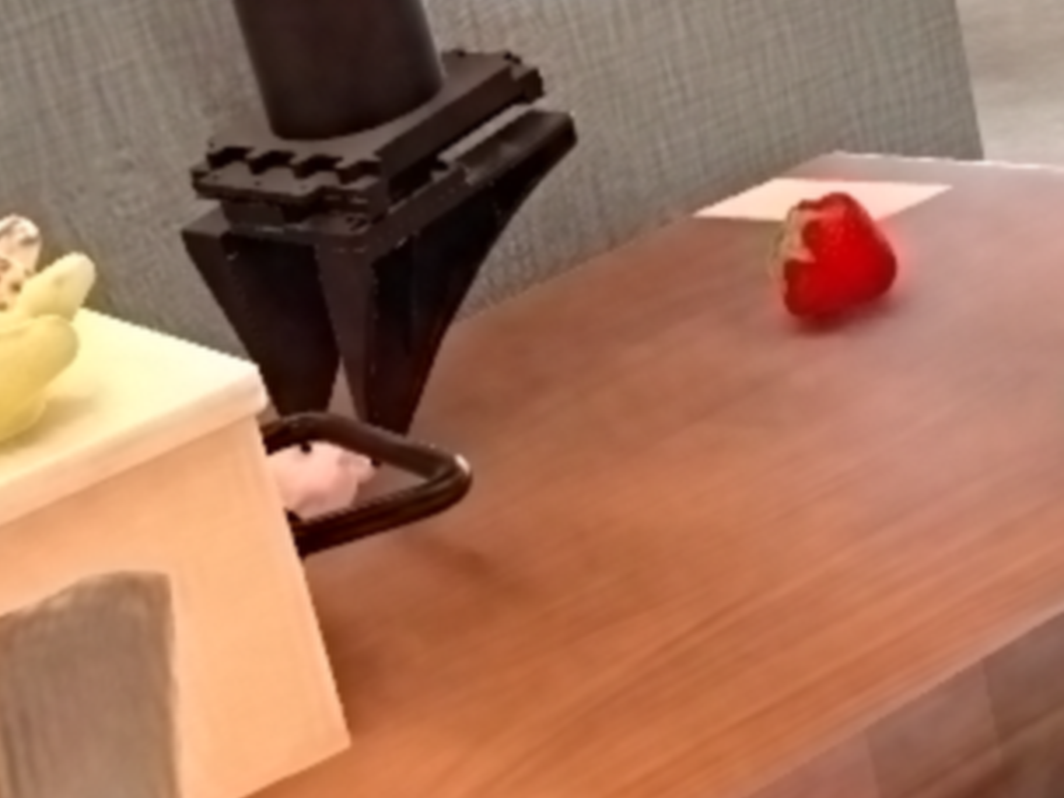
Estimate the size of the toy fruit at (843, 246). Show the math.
Real span ≈ 3.8 cm
Edges: (774, 278), (881, 229)
Span in the image = √((881 − 774)² + (278 − 229)²) = 118 px
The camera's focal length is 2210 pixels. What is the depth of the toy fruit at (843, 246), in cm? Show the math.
Depth = focal length × real span / span in the image = 2210 × 3.8 / 118 = 71.2 cm
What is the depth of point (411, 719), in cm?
54.9
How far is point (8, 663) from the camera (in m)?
0.502
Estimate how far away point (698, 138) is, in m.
0.899
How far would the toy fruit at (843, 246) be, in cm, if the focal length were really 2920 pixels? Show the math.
Depth = focal length × real span / span in the image = 2920 × 3.8 / 118 = 94.0 cm
